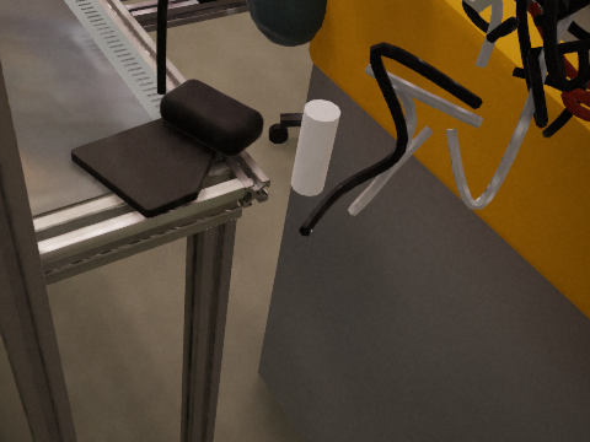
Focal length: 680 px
farther one between the surface at (134,25) and the black rounded block at pixel (221,117): The surface at (134,25)
farther one between the flat black slab at pixel (153,181) and the surface at (30,264): The flat black slab at pixel (153,181)
farther one between the surface at (6,100) and the surface at (181,97): The surface at (181,97)
farther one between the surface at (247,120) and the surface at (422,135): The surface at (247,120)
the surface at (401,114) camera depth: 0.335 metres
estimated 3D distance, the black rounded block at pixel (221,117) to the surface at (181,97): 0.050 metres
estimated 3D distance, the surface at (30,264) to the flat black slab at pixel (153,181): 0.176 metres
